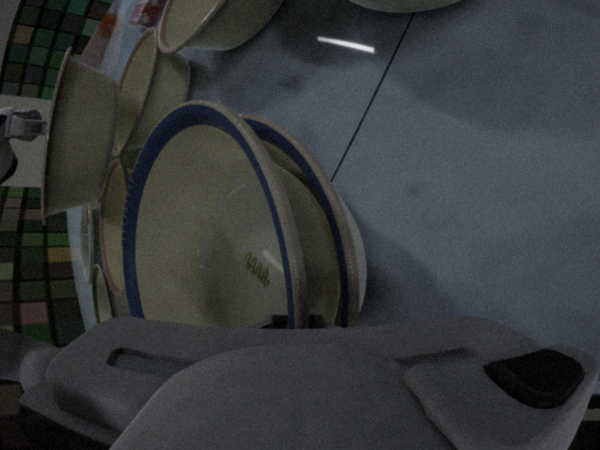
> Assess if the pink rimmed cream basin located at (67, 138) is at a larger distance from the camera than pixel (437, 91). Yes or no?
yes
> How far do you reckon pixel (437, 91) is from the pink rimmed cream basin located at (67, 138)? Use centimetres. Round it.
52 centimetres
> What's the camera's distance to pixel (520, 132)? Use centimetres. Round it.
21 centimetres
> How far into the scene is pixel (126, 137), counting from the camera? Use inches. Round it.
27 inches
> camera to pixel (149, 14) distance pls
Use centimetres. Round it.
85 centimetres
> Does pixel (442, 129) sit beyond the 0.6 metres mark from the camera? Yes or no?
no
